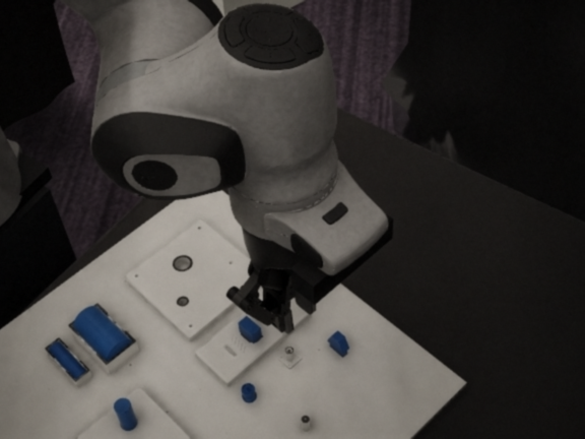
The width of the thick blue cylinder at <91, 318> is 1.3 in.
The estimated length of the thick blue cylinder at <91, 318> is 2.3 in.
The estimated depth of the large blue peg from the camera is 33.8 in.
